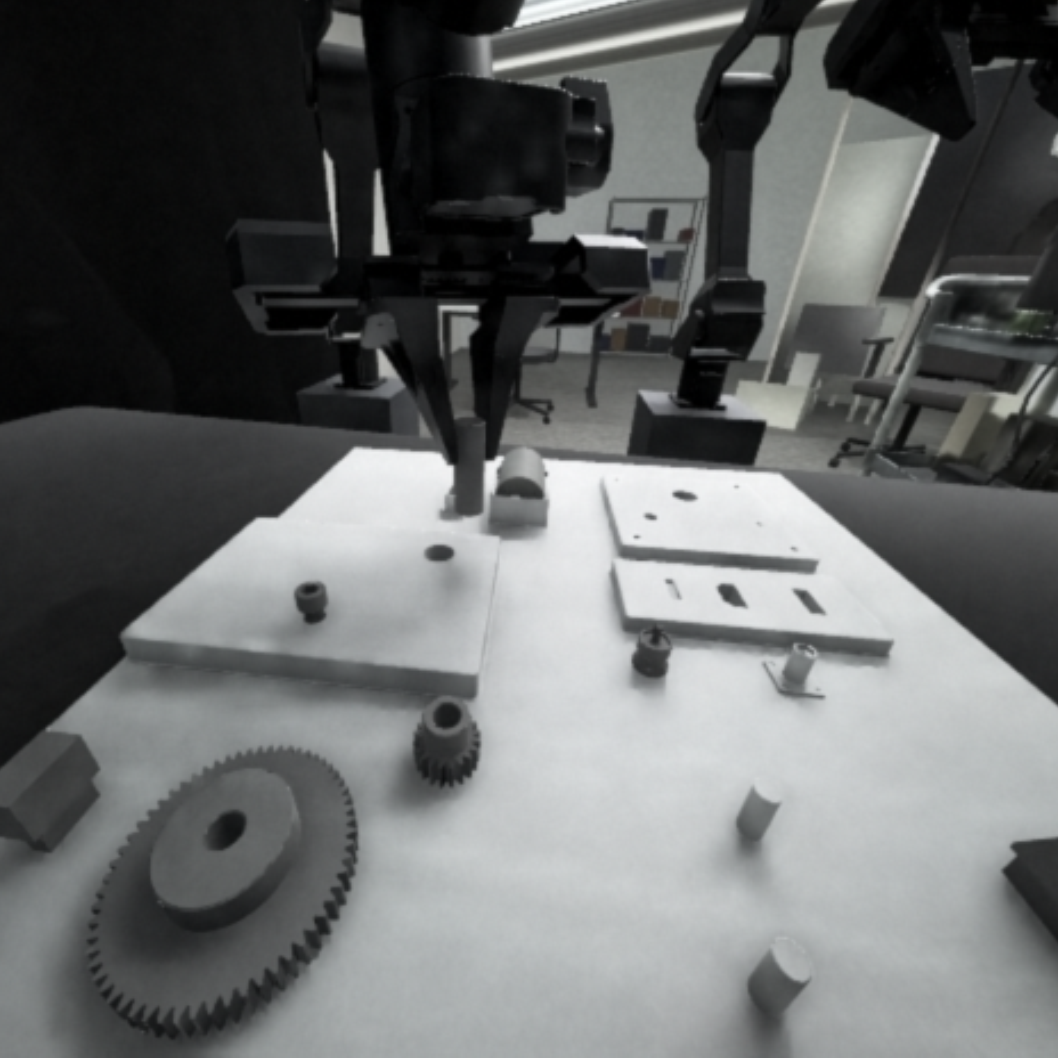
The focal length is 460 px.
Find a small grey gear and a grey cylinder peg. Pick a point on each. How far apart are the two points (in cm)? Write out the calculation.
Small grey gear: at (438, 746), depth ≈ 14.4 cm
Grey cylinder peg: at (470, 482), depth ≈ 22.8 cm
Offset across the image ≈ 8.9 cm
Depth offset = 22.8 - 14.4 = 8.4 cm
Distance = √(offset across the image² + depth offset²) = √(8.9² + 8.4²) = 12.2 cm
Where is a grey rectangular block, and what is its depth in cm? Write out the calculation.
Location: (42, 787)
Edge pixels: (11, 757), (73, 825)
Size in the image = √((73 - 11)² + (825 - 757)²) = 92 px
Actual size ≈ 2.7 cm
Distance from the camera = focal length × actual size / size in the image = 460 × 2.7 / 92 = 13.5 cm
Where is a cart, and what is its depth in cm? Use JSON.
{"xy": [1024, 350], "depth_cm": 91.0}
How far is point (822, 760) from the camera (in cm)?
15.9
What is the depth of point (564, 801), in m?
0.145
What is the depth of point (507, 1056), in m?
0.097
